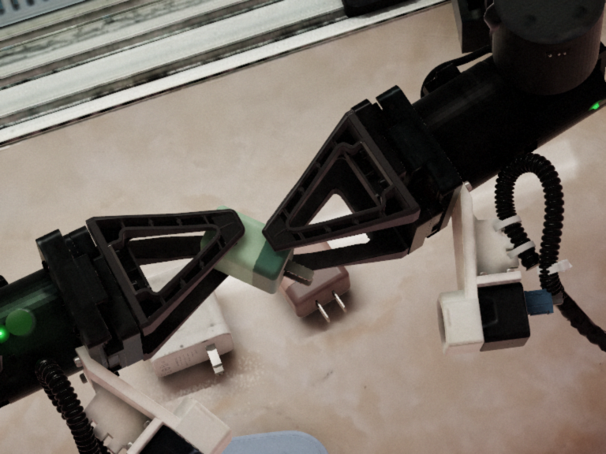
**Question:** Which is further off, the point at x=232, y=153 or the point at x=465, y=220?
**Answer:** point at x=232, y=153

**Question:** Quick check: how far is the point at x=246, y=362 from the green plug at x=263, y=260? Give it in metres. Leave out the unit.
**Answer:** 0.26

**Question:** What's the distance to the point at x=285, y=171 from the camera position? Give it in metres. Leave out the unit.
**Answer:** 1.43

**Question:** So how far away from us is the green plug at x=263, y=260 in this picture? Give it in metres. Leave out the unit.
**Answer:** 1.13

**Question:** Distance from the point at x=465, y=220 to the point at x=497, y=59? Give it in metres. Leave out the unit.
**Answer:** 0.09

